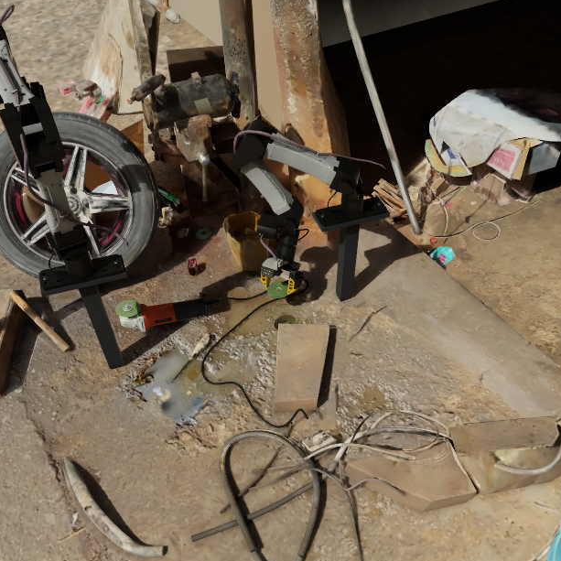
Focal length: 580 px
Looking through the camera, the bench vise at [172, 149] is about 6.0 ft away.
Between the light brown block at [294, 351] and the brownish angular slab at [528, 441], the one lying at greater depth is the light brown block.
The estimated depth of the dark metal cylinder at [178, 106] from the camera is 5.4 ft.
